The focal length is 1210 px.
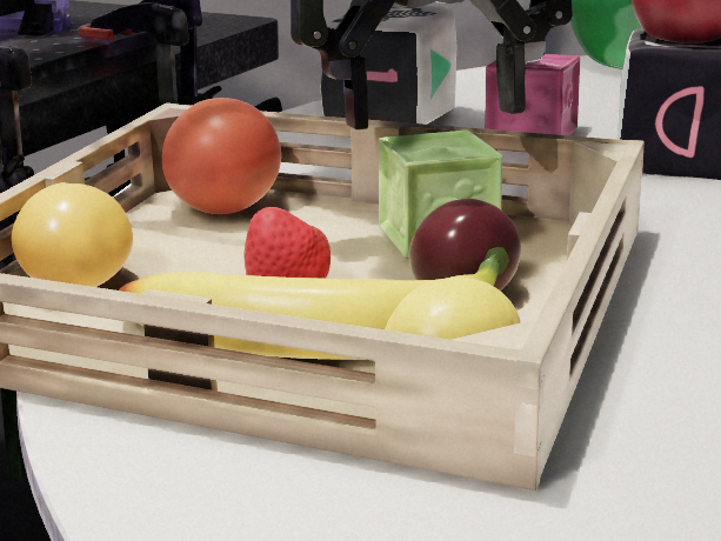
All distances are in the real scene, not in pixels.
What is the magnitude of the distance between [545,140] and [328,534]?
32.7 cm

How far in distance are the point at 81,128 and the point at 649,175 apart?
418 mm

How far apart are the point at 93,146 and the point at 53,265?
0.403 ft

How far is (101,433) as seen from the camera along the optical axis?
0.497 metres

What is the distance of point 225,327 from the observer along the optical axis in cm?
47.7

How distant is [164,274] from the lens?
56.1cm

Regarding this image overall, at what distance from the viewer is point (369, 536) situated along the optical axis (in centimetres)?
43.3

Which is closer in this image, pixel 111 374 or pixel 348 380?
pixel 348 380

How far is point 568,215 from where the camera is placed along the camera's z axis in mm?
703

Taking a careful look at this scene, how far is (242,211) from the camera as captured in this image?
72.5cm

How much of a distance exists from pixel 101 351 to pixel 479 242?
188 mm

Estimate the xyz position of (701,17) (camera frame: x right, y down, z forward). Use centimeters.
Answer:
(20.8, -15.6, 75.6)

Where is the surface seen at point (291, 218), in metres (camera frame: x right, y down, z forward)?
(-0.034, -0.026, 0.590)

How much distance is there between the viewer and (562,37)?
173.4 centimetres

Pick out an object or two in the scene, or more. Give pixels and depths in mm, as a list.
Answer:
- orange fruit (227,151): 679 mm
- yellow fruit (57,221): 585 mm
- patterned cube (707,118): 770 mm
- dark plum (453,242): 580 mm

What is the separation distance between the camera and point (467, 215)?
1.915ft
